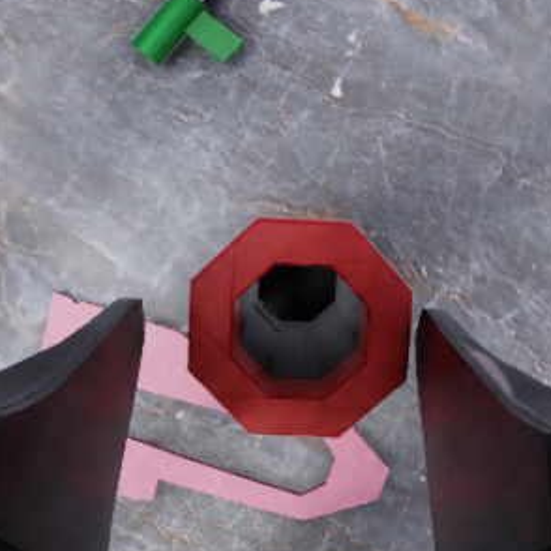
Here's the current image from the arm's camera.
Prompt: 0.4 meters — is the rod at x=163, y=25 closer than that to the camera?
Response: yep

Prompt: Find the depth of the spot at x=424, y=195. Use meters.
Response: 0.245 meters or so.

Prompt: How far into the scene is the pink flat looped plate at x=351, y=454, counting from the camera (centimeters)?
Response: Roughly 25.5 centimeters.

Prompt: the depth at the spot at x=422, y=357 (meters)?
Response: 0.145 meters from the camera.

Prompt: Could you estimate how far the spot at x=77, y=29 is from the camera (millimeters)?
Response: Roughly 242 millimeters from the viewpoint.

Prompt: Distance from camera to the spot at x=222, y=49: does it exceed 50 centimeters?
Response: nope

